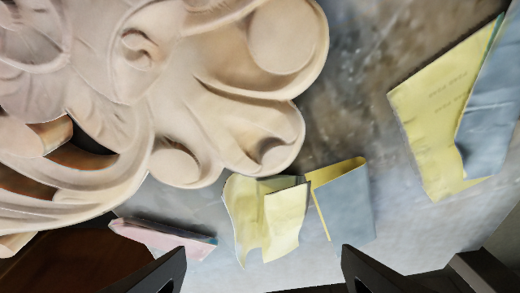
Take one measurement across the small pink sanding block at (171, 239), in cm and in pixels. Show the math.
True span: about 10.4 cm
Endpoints: (109, 223), (211, 250)
Apparent span = sqrt((211 - 109)^2 + (250 - 223)^2) = 106 px
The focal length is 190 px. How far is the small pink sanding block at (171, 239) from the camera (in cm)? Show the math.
Distance from the camera = focal length * true span / apparent span = 190 * 10.4 / 106 = 18.6 cm
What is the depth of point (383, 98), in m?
0.138
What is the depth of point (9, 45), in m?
0.093
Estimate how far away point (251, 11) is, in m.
0.090
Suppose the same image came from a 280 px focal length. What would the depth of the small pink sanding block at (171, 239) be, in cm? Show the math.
Distance from the camera = focal length * true span / apparent span = 280 * 10.4 / 106 = 27.5 cm
